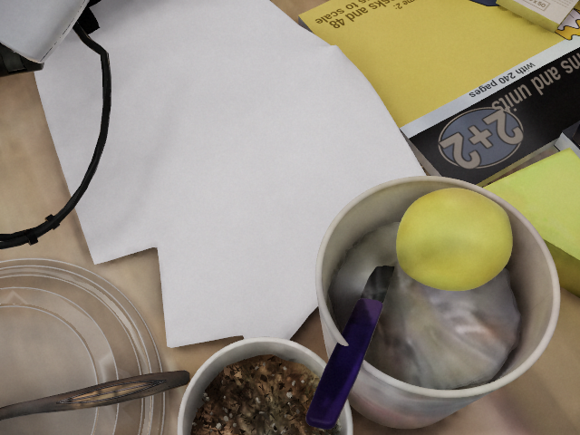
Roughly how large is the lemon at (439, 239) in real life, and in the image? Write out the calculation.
Real size ≈ 4.7 cm
Endpoints: (396, 239), (512, 239)
Apparent size = 512 − 396 = 116 px
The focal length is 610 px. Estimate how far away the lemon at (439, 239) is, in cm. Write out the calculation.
Distance from the camera = focal length × real size ÷ apparent size = 610 × 4.7 ÷ 116 = 24.7 cm
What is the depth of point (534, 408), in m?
0.34
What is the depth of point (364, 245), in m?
0.29
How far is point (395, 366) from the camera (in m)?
0.26
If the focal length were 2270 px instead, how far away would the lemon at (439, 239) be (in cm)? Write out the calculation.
Distance from the camera = focal length × real size ÷ apparent size = 2270 × 4.7 ÷ 116 = 92.0 cm
